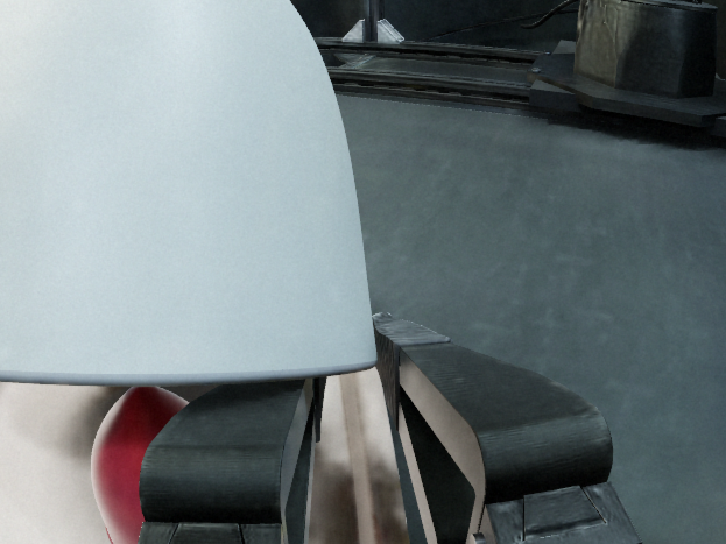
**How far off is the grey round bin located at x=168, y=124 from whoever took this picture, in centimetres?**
8.7cm

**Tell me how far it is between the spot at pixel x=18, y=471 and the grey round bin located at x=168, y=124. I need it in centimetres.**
13.0cm

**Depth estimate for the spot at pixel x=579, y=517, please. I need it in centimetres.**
6.6cm

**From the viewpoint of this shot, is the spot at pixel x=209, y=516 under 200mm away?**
yes

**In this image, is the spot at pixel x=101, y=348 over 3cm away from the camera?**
yes

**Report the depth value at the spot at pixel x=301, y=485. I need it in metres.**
0.109m

